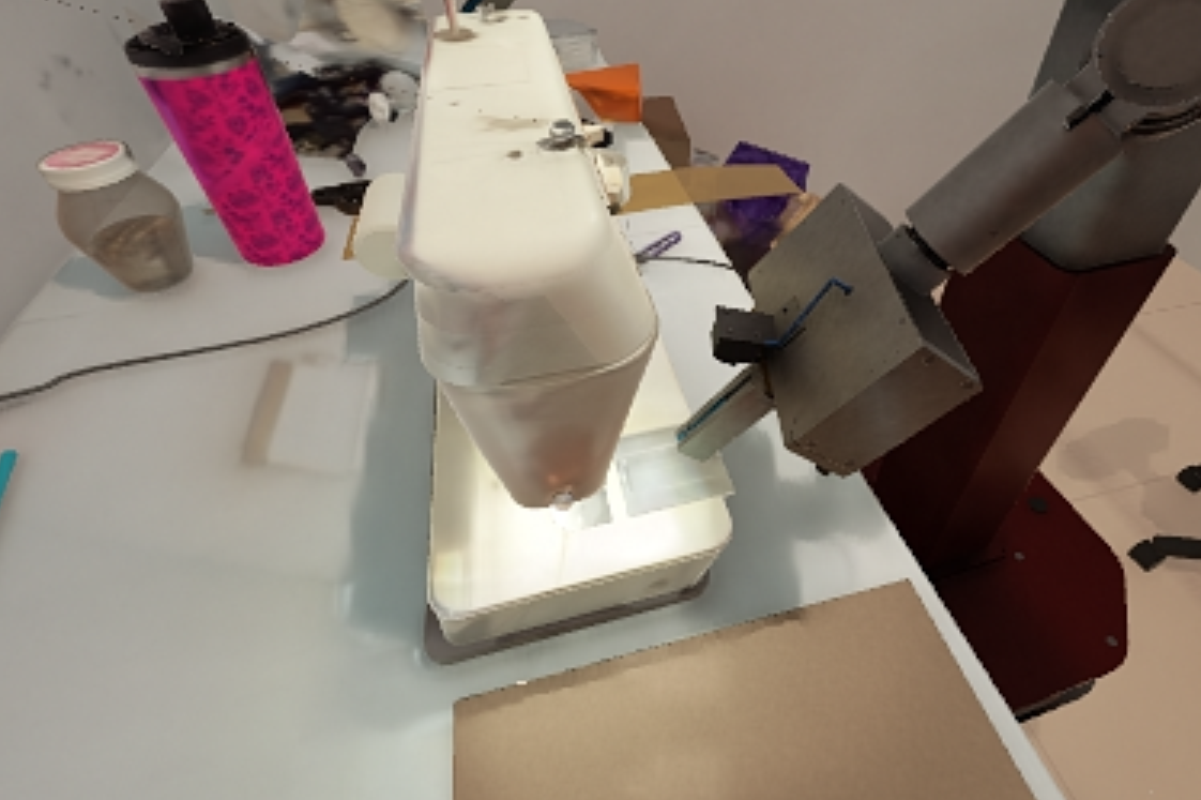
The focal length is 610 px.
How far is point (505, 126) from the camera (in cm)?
31.0
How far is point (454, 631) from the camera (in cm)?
35.6
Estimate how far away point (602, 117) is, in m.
1.01
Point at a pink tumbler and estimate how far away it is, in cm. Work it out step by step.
Pixel: (242, 152)
Edge pixels: (196, 64), (306, 256)
Size in pixels = √((306 − 196)² + (256 − 64)²) = 221 px
Physical size ≈ 21.6 cm
Depth = focal length × physical size / size in pixels = 610 × 21.6 / 221 = 59.6 cm
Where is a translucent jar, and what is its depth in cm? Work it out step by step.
Pixel: (142, 220)
Edge pixels: (111, 183), (138, 292)
Size in pixels = √((138 − 111)² + (292 − 183)²) = 112 px
Physical size ≈ 11.9 cm
Depth = focal length × physical size / size in pixels = 610 × 11.9 / 112 = 64.8 cm
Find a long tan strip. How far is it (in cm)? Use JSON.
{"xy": [759, 184], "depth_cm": 85.7}
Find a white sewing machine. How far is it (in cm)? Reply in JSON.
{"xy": [537, 499], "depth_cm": 30.2}
